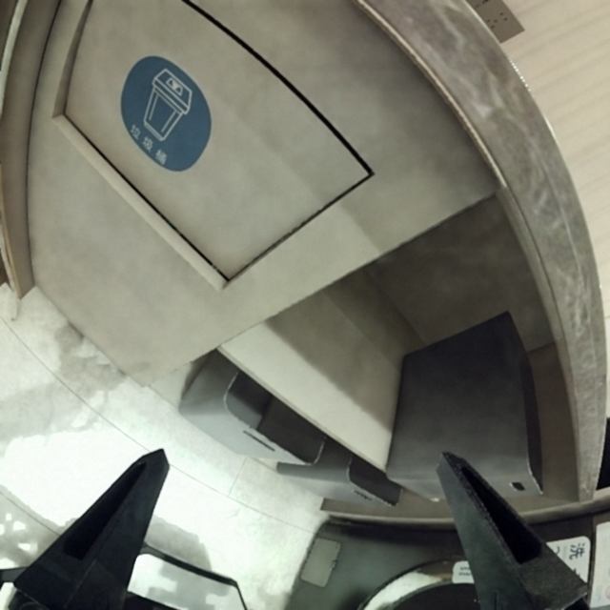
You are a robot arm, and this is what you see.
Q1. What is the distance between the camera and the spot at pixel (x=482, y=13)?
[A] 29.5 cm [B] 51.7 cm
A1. A

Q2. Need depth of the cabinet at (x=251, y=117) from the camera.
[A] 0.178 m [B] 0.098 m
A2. A

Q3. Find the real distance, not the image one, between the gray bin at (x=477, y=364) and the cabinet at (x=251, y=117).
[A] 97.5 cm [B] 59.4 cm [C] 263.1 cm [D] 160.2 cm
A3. B

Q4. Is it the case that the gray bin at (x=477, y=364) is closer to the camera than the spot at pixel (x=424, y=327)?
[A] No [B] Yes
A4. B

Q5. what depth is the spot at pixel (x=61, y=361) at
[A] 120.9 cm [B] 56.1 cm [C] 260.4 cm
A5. B

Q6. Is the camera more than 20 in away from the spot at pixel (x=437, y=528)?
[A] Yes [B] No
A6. A

